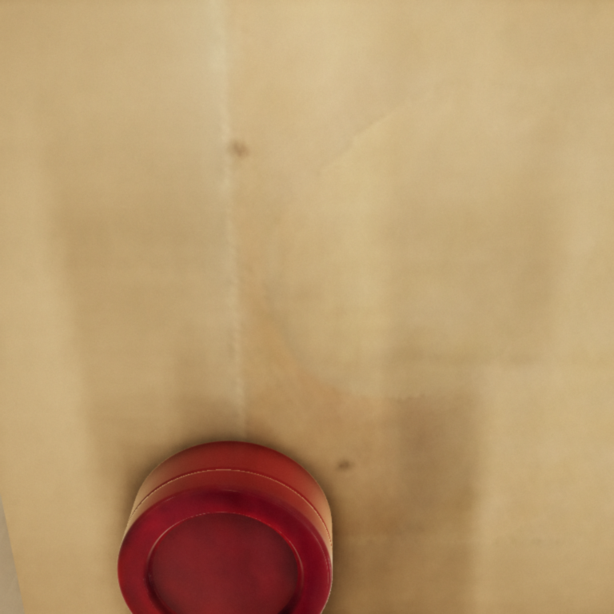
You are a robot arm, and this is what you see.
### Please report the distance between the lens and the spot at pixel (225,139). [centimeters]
Around 12.6 cm.

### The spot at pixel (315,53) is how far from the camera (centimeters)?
Approximately 12.1 cm.

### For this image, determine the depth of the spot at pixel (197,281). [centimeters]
Close to 13.5 cm.

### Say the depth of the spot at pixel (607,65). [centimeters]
12.2 cm.

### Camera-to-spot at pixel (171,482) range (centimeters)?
Roughly 13.8 cm from the viewpoint.

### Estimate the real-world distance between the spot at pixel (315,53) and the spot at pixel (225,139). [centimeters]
Best guess: 2.2 cm.

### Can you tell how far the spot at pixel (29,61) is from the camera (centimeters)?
12.1 cm from the camera.

